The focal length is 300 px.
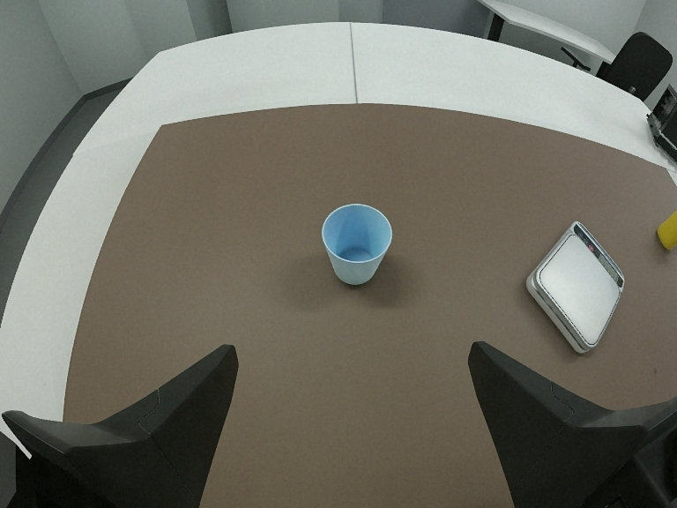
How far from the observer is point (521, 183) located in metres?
0.474

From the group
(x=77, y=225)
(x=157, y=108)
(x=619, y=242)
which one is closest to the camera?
(x=619, y=242)

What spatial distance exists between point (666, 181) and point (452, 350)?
3.398 ft

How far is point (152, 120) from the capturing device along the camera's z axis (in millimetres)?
622

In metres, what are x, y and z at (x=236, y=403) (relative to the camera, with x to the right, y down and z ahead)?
(-0.120, 0.176, 0.308)

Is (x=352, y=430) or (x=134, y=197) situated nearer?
(x=352, y=430)

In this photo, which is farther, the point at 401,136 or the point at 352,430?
the point at 401,136

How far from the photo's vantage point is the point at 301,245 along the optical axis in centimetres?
40.9

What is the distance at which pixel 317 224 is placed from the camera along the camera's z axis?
0.426 meters

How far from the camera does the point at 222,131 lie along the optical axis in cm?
55.7

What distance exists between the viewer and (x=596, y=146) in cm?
55.7

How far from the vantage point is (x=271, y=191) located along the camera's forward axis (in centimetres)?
46.0

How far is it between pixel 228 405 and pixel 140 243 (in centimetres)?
45.2

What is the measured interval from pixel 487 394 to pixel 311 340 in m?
0.280

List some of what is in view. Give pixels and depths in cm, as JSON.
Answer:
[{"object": "light blue cup", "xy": [364, 227], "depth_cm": 36.4}]

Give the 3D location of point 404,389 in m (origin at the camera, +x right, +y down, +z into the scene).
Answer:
(0.076, 0.156, 0.315)

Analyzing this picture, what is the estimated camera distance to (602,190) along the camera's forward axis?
481 mm

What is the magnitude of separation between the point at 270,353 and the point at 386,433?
0.544ft
